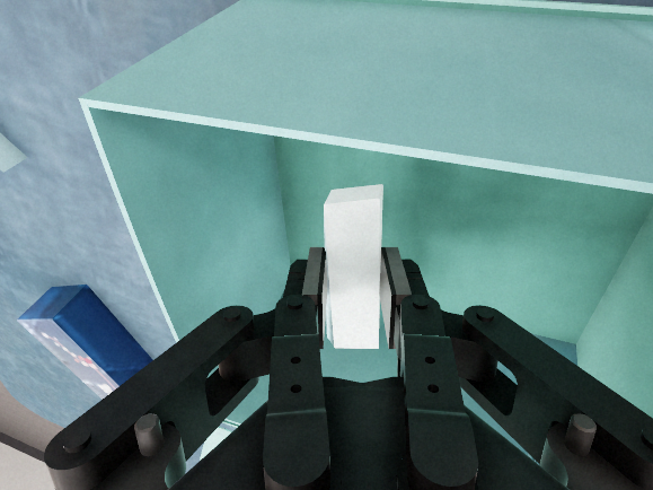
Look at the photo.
[request] What's the distance to the dark blue box at (80,320) from the camera position?
[reply] 36.3 centimetres
[request] In this picture, how far from the camera is the point at (254,355)?
[reply] 13.1 centimetres
[request] From this vantage point, how far off is the point at (377,33)?
[reply] 12.5 centimetres
